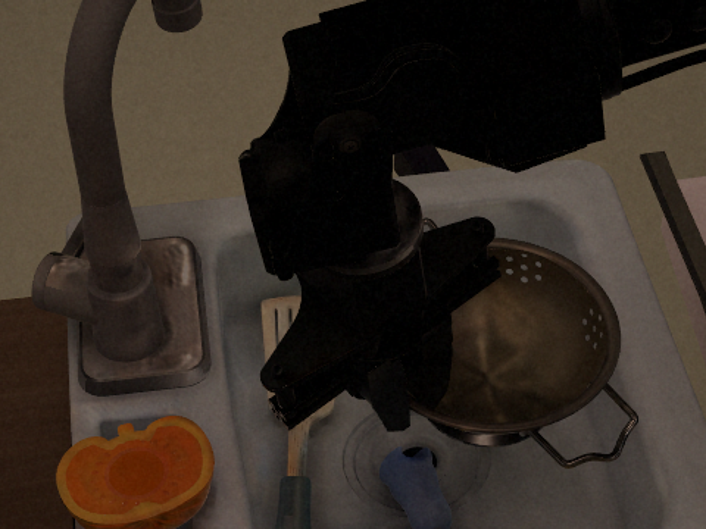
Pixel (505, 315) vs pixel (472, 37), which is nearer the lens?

pixel (472, 37)

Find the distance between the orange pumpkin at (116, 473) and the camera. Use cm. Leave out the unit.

62.1

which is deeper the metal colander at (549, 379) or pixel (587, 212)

pixel (587, 212)

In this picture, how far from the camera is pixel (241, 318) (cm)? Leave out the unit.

78.9

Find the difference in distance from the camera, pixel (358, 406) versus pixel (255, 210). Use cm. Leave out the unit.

26.6

